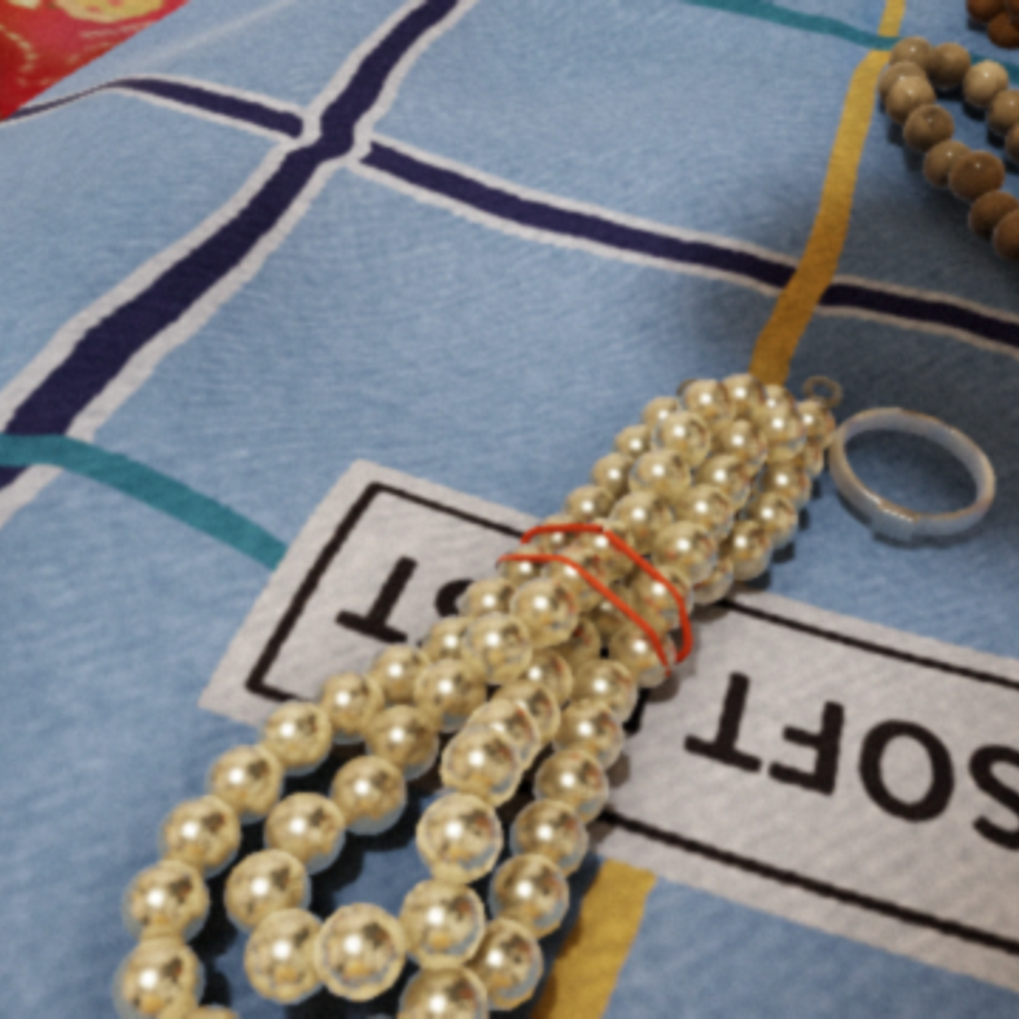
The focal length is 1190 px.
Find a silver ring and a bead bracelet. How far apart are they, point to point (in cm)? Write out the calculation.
Silver ring: at (898, 525), depth: about 14.7 cm
Bead bracelet: at (977, 182), depth: about 19.1 cm
Difference in the image plane: about 6.0 cm
Depth difference = 19.1 - 14.7 = 4.4 cm
Total distance = sqrt(difference in the image plane^2 + depth difference^2) = sqrt(6.0^2 + 4.4^2) = 7.4 cm
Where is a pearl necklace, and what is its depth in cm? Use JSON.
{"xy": [550, 612], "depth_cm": 11.7}
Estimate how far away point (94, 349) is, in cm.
14.6
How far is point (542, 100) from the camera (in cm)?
22.0
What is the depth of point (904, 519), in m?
0.146
